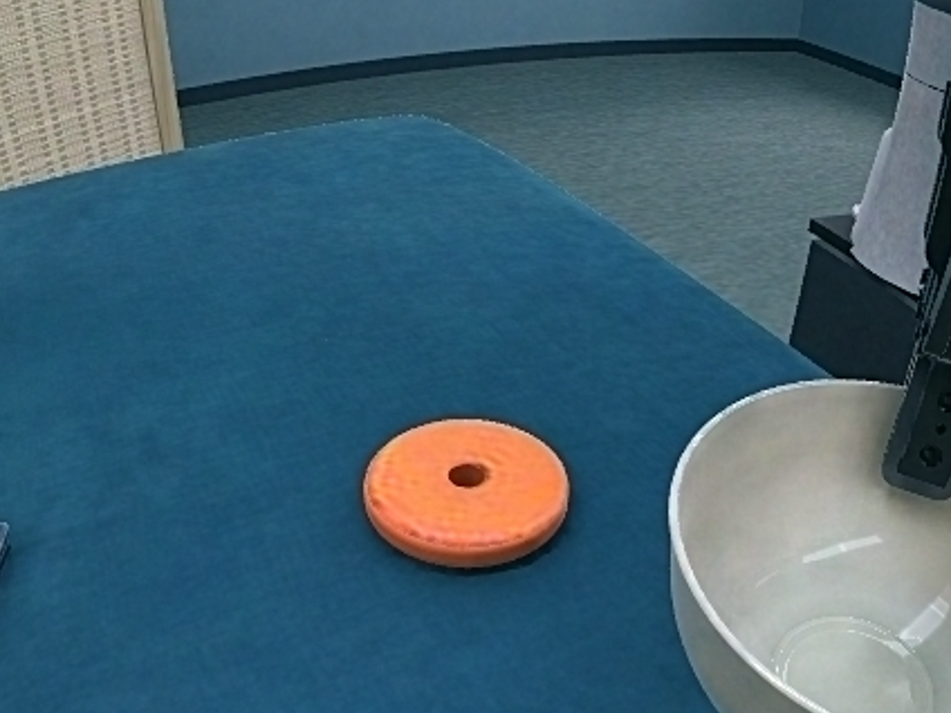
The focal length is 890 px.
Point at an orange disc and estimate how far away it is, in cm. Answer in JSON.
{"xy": [442, 465], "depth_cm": 38.3}
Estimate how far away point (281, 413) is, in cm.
43.6
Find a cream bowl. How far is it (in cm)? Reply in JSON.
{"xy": [871, 617], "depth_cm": 23.0}
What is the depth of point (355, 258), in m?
0.576
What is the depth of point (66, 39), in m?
0.966
